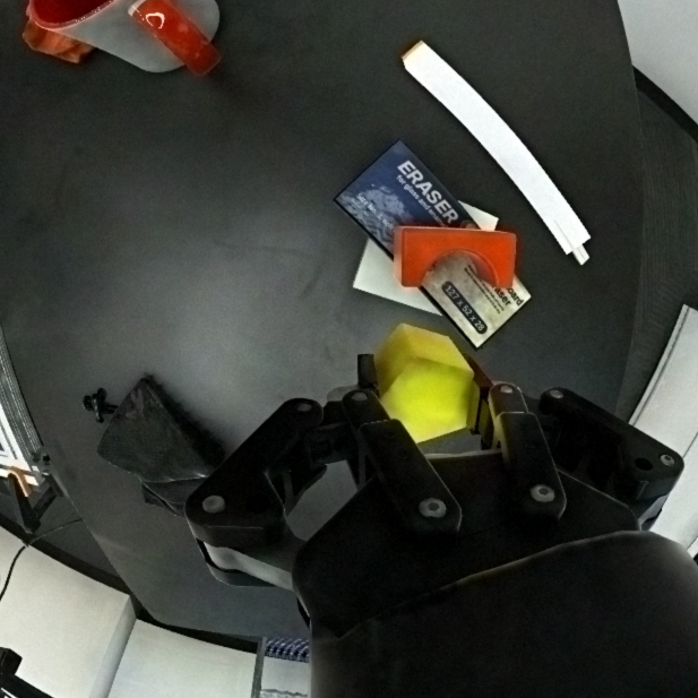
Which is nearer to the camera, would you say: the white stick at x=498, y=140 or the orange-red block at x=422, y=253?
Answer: The orange-red block is closer to the camera.
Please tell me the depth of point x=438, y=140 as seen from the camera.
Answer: 213 mm, roughly.
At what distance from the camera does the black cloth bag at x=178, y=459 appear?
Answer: The camera is 268 mm from the black cloth bag at x=178, y=459.
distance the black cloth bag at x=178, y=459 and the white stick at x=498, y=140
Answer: Estimated: 338 mm.
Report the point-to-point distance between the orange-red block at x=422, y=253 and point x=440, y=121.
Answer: About 114 mm.
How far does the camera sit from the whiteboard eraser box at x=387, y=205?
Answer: The whiteboard eraser box at x=387, y=205 sits about 191 mm away.
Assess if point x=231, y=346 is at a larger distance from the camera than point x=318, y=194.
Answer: Yep.
